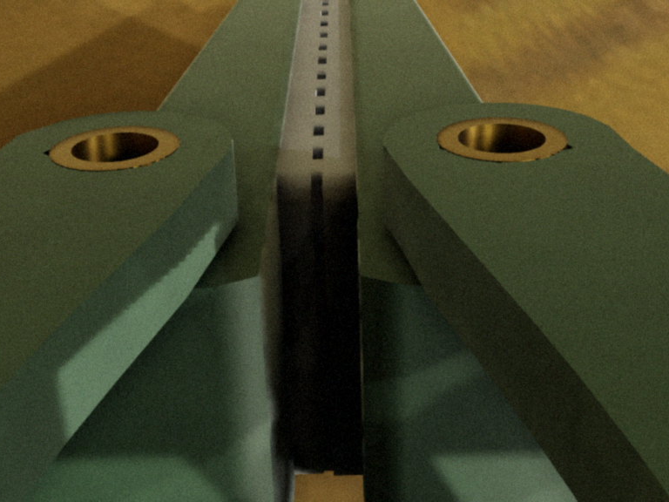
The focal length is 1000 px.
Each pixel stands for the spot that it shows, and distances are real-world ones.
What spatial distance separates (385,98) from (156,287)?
0.03m

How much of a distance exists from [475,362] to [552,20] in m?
0.11

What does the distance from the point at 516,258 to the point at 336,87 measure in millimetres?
40

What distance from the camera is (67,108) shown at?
0.393 ft

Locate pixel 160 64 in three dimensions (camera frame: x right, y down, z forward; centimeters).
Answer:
(-2.2, -2.4, 12.7)

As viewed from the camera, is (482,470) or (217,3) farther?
(217,3)

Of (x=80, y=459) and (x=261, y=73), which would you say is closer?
(x=80, y=459)

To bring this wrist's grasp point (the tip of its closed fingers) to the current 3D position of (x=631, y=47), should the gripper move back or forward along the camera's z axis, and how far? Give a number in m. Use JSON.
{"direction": "forward", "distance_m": 0.027}

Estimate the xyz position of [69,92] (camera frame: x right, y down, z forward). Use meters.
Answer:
(-0.032, -0.019, 0.121)

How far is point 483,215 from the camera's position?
0.126 ft

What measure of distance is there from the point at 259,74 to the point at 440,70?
13mm

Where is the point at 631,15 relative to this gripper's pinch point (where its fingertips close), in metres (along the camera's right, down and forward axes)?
(0.046, -0.013, 0.032)

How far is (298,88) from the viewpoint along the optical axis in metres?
0.07

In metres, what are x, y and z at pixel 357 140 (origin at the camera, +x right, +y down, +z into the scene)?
(0.001, -0.007, 0.061)

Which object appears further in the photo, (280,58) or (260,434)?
(280,58)

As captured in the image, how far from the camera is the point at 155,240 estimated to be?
0.04 meters

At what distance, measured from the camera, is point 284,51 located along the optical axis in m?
0.08

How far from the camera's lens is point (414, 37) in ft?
0.27

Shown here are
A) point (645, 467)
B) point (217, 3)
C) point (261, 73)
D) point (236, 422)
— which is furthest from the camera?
point (217, 3)

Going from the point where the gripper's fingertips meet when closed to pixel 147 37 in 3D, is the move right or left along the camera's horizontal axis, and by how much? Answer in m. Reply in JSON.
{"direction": "left", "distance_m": 0.024}

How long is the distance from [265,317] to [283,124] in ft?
0.07

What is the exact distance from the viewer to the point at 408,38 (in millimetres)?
81

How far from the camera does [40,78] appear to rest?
121mm

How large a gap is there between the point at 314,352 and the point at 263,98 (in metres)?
0.02

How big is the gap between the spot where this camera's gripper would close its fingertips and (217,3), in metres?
0.02

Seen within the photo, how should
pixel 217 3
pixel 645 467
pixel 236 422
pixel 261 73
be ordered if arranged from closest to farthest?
pixel 645 467
pixel 236 422
pixel 261 73
pixel 217 3

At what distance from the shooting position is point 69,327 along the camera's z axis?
1.28 inches
